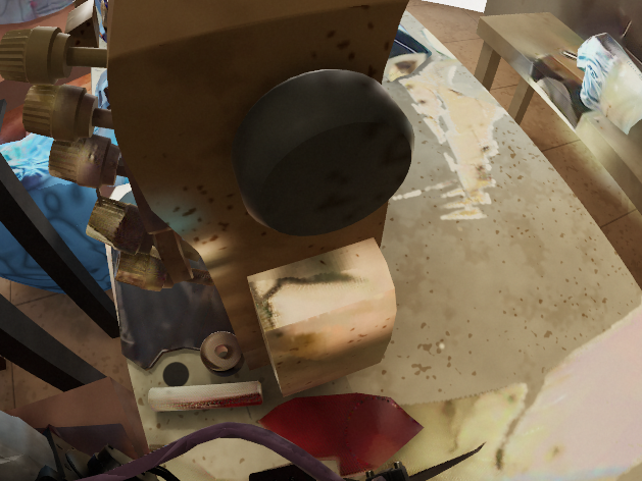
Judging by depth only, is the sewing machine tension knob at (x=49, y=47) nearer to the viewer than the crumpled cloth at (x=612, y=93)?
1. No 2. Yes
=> 2.
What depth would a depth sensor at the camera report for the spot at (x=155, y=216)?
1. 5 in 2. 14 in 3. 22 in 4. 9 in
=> 4.
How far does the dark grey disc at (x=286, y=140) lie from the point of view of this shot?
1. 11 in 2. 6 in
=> 2.
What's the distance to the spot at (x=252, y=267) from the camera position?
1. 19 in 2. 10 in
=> 2.
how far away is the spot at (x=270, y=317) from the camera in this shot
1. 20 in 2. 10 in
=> 2.
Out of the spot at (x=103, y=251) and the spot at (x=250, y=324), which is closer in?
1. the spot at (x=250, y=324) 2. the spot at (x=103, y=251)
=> 1.
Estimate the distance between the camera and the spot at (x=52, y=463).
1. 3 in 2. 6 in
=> 2.
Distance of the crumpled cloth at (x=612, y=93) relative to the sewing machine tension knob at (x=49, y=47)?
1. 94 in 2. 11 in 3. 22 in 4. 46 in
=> 4.
